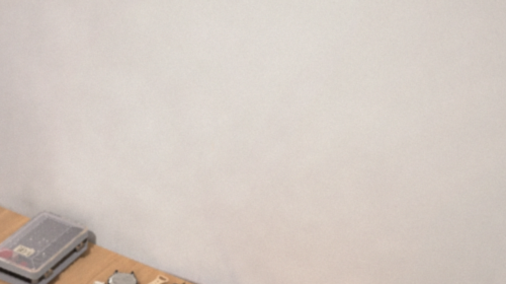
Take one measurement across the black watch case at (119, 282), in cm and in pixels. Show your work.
True span ≈ 4.8 cm
Edge pixels: (107, 282), (137, 282)
Span in pixels = 137 − 107 = 30 px
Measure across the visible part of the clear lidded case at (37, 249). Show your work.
True span ≈ 10.2 cm
Edge pixels: (19, 228), (58, 273)
Span in pixels = √((58 − 19)² + (273 − 228)²) = 60 px
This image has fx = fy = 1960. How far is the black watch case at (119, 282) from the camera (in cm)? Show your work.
Distance from the camera = focal length × true span ÷ span in pixels = 1960 × 4.8 ÷ 30 = 313.6 cm
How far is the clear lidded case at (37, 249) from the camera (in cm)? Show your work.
Distance from the camera = focal length × true span ÷ span in pixels = 1960 × 10.2 ÷ 60 = 333.2 cm
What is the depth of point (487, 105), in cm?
275.2
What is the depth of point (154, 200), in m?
3.171
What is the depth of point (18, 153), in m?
3.274
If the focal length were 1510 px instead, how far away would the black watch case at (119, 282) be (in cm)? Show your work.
Distance from the camera = focal length × true span ÷ span in pixels = 1510 × 4.8 ÷ 30 = 241.6 cm
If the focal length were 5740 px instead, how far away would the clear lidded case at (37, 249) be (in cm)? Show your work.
Distance from the camera = focal length × true span ÷ span in pixels = 5740 × 10.2 ÷ 60 = 975.8 cm
